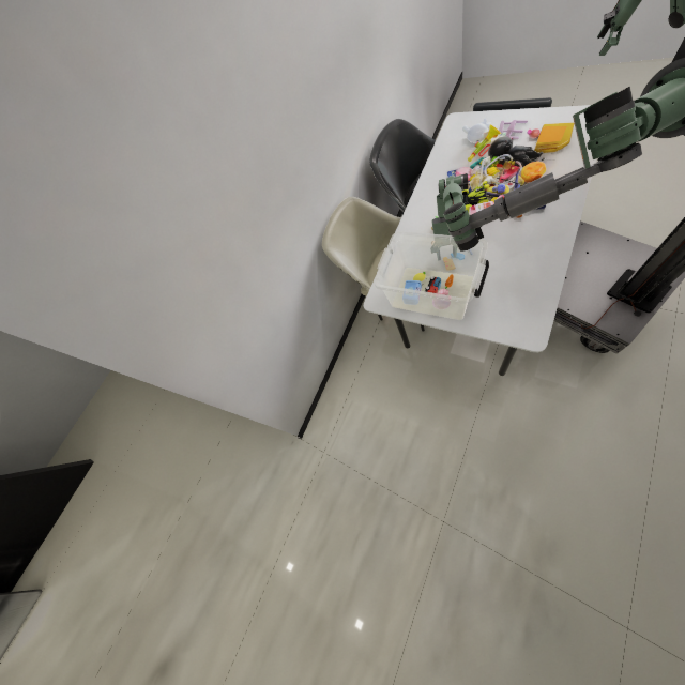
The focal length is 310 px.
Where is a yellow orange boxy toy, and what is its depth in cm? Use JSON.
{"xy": [557, 140], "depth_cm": 151.6}
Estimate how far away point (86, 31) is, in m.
0.71
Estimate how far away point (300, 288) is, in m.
1.69
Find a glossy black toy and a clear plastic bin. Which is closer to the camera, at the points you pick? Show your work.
Glossy black toy: pixel (503, 145), depth ~ 154.6 cm
Clear plastic bin: pixel (466, 271), depth ~ 140.2 cm
Comparison: 140.2 < 154.6
Closer to the camera: clear plastic bin
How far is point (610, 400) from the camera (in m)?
1.67
